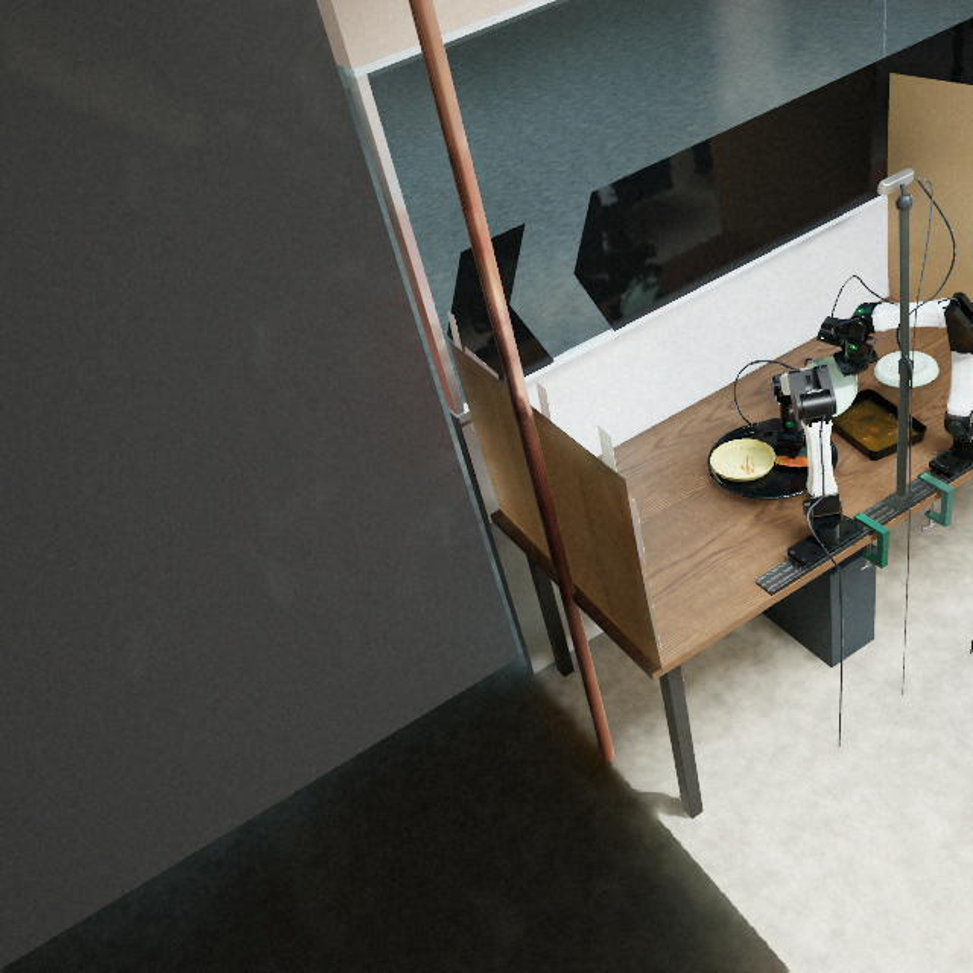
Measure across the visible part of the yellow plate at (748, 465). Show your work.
True span ~ 18.4 cm
Edge pixels: (710, 460), (774, 460)
Apparent span = 774 - 710 = 64 px
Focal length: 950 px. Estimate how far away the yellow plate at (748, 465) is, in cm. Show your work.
Depth = focal length * true span / apparent span = 950 * 18.4 / 64 = 273.1 cm
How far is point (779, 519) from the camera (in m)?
2.60
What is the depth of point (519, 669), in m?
3.37
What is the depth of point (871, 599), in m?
3.00
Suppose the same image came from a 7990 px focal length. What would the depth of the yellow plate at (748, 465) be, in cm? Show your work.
Depth = focal length * true span / apparent span = 7990 * 18.4 / 64 = 2297.1 cm
